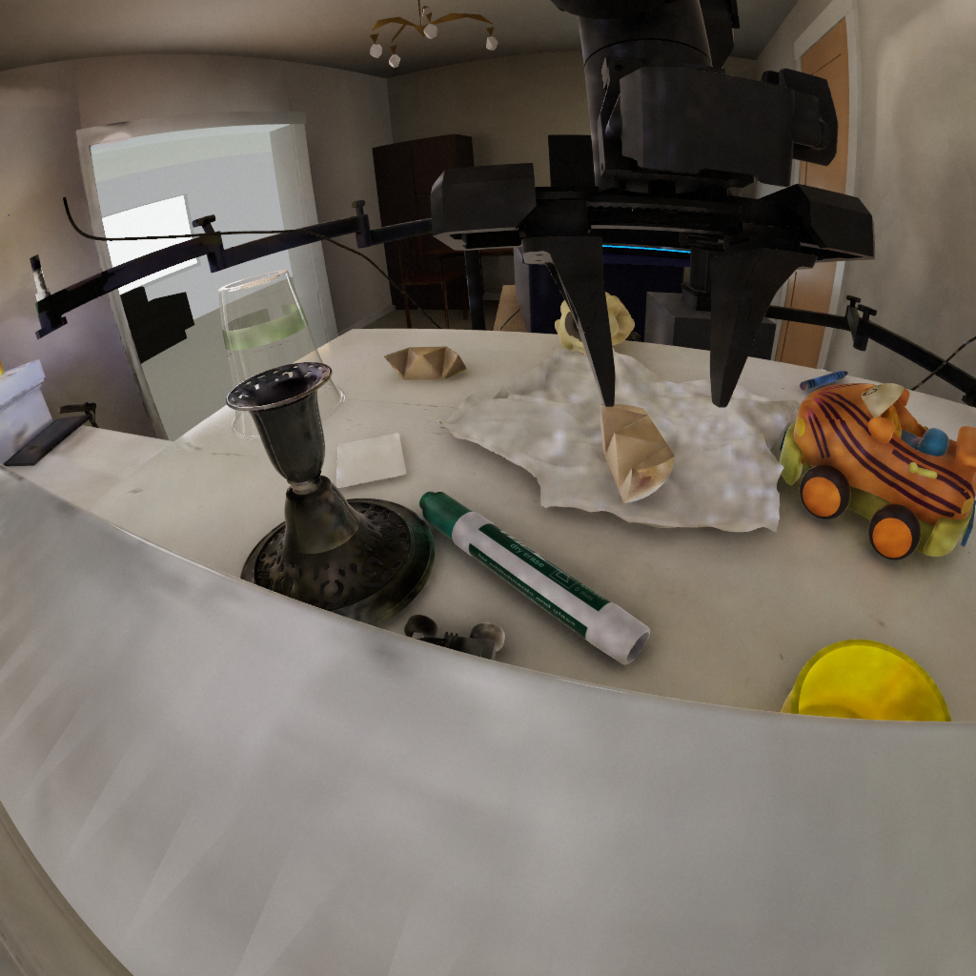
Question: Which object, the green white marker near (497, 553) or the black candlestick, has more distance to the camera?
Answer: The green white marker

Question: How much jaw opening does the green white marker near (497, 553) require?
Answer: 1.6 cm

